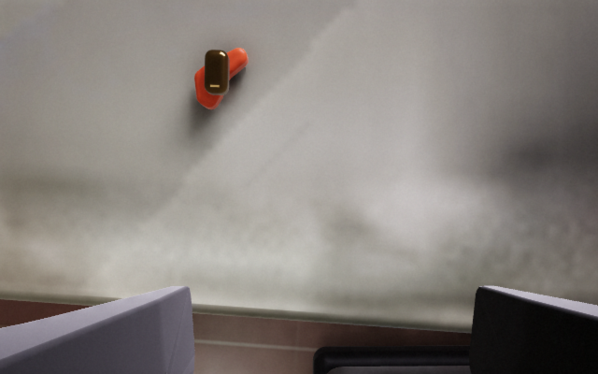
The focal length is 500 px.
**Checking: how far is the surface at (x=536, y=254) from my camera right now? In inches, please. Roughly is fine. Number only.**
7

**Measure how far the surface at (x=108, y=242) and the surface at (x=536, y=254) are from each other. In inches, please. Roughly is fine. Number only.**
6

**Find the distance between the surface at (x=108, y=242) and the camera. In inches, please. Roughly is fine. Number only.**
7

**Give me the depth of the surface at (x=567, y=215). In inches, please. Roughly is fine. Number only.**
7

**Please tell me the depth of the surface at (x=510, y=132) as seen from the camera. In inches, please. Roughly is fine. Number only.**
7

